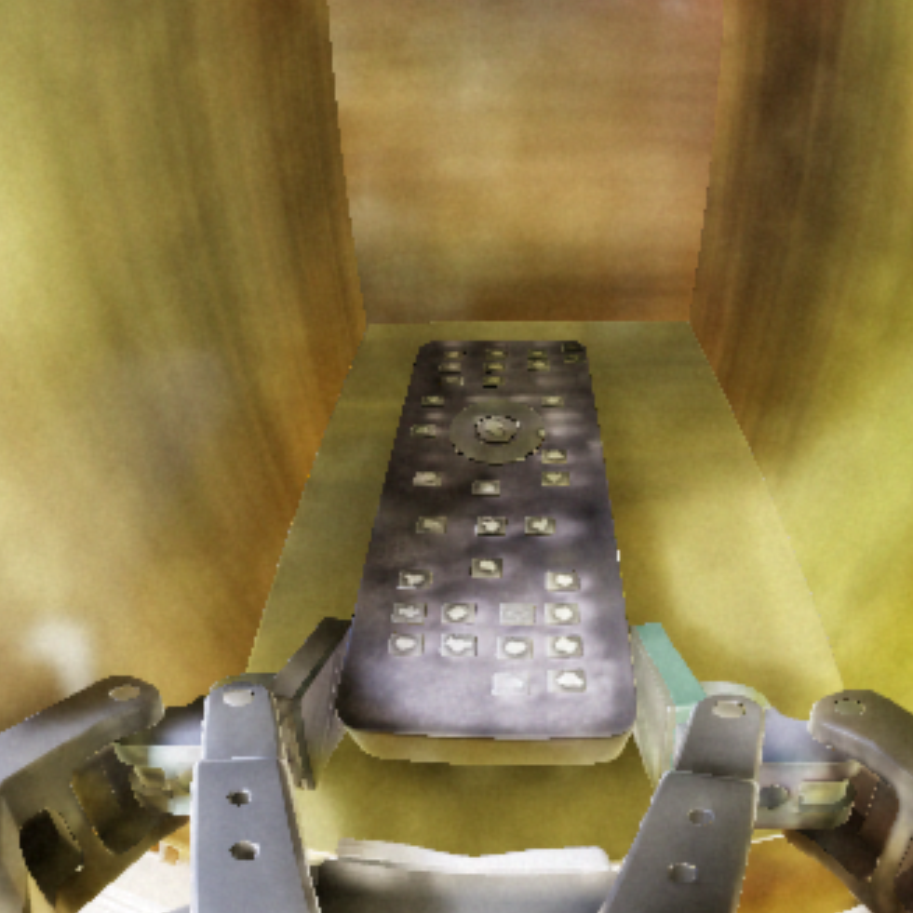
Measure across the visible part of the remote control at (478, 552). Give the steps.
Real size ≈ 5.8 cm
Edges: (365, 552), (619, 552)
Size in the image = 619 − 365 = 254 px
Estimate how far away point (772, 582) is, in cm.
15.1
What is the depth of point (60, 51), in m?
0.061
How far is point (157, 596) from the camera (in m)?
0.096
